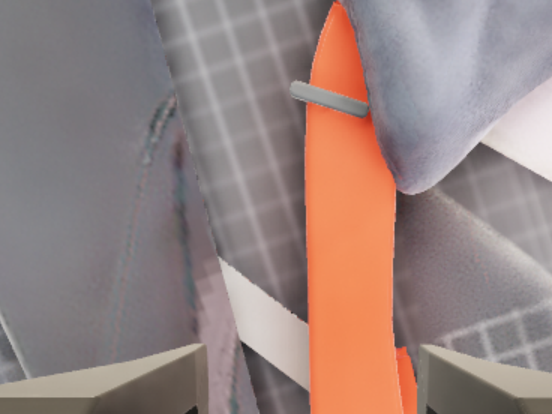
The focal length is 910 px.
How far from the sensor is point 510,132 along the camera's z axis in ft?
0.777

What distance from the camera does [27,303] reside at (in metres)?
0.246

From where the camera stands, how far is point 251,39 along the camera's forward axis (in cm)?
24.0

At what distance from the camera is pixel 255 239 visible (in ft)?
0.807

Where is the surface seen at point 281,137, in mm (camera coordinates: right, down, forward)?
(1, -19, 243)

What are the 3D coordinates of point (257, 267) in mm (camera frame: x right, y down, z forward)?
(-5, 16, 247)

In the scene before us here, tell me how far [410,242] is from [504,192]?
0.028 meters

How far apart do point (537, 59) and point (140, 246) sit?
4.43 inches

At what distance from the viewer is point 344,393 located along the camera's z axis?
0.229 metres

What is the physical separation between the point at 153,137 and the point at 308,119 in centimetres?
4.3

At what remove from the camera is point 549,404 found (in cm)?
10.2

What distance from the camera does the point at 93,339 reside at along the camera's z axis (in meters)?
0.247

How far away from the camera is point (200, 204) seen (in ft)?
0.792
